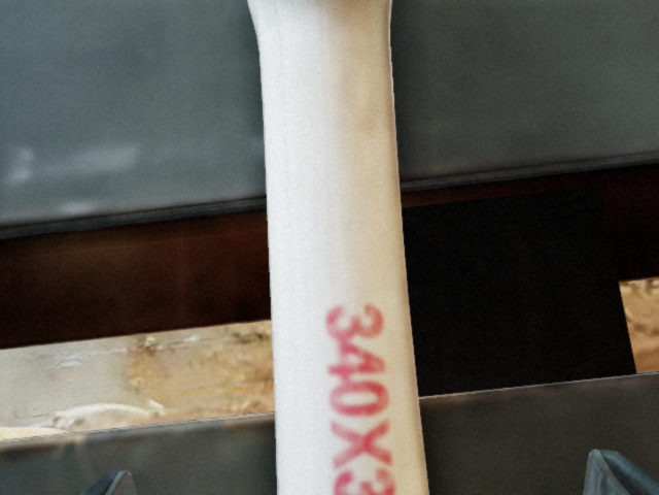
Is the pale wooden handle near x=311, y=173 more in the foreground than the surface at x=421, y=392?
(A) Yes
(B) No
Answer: A
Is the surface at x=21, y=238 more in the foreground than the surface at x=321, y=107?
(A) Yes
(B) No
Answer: B
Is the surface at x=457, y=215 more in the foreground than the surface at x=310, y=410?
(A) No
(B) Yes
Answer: A
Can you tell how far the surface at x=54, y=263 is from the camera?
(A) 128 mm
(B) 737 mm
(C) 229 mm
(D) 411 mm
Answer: D
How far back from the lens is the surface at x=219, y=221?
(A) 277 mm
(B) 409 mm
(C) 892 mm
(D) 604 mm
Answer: B
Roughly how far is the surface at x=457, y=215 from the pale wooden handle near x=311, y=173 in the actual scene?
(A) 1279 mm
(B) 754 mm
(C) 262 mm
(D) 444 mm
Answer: C
